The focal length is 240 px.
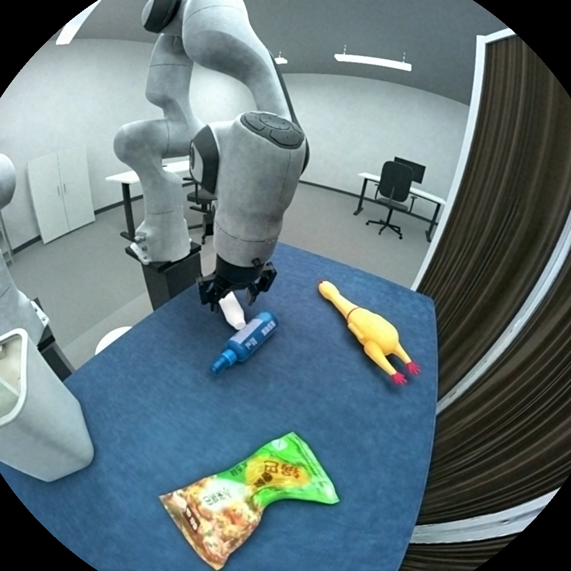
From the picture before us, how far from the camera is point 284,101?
0.28 m

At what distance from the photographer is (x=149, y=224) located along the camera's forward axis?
549 millimetres

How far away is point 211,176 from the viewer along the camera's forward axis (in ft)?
0.79

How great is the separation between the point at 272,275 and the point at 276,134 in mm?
253

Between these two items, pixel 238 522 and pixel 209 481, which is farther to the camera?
pixel 209 481

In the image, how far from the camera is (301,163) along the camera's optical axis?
0.22 metres

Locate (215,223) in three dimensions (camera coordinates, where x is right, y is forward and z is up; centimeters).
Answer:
(-8.8, 28.0, 7.8)

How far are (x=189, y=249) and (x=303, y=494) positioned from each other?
2.163 feet

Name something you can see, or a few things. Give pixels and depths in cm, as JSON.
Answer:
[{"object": "blue spray bottle", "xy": [251, 343], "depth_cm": 38.4}, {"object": "yellow rubber chicken", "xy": [374, 325], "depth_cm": 41.7}]

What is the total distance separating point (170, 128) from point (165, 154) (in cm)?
6.9

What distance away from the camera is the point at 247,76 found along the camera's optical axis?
26.8cm

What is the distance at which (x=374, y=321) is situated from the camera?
0.42 m

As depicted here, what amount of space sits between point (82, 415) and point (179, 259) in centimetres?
47.9

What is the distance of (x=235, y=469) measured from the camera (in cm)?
22.5

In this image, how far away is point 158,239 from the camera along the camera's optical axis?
56.4 centimetres

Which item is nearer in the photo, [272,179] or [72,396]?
[272,179]

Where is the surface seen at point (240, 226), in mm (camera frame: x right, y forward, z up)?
(-50, 254, 66)

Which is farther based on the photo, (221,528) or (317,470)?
(317,470)
